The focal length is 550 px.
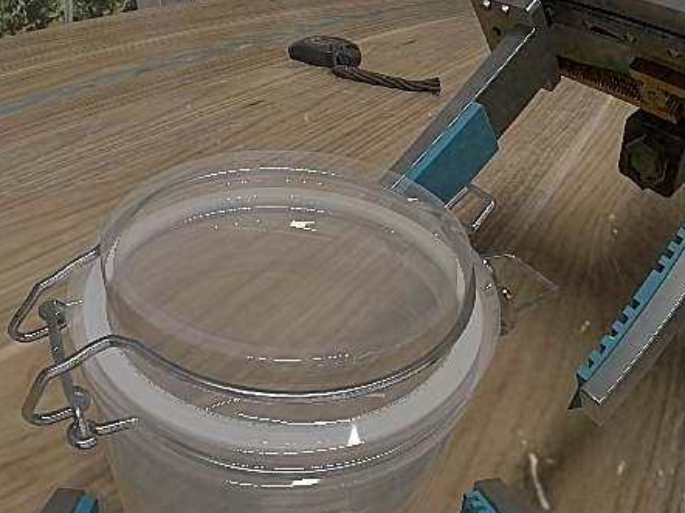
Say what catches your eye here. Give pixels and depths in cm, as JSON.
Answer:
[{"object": "clear hinged jar", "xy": [217, 395], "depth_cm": 7.4}]

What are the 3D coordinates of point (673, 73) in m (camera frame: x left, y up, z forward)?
(-0.101, 0.048, 0.139)

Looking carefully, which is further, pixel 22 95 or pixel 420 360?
pixel 22 95

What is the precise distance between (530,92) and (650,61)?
0.042 meters

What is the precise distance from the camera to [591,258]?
0.262 metres

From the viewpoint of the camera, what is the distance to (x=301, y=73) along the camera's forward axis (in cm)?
47.1

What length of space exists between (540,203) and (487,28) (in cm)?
14.9

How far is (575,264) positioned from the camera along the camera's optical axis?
10.10 inches

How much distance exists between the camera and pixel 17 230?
233 millimetres

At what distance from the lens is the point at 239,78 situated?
0.448 m

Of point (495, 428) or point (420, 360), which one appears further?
point (495, 428)

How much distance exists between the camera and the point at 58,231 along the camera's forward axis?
0.237 meters

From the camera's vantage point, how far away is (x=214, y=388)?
2.83 inches

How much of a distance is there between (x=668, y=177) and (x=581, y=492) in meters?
0.104

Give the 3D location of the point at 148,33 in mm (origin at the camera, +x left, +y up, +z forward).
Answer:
(223, 258, 575)

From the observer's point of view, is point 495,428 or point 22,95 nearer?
point 495,428

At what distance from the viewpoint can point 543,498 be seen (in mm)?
152

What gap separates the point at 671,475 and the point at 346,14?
716 millimetres
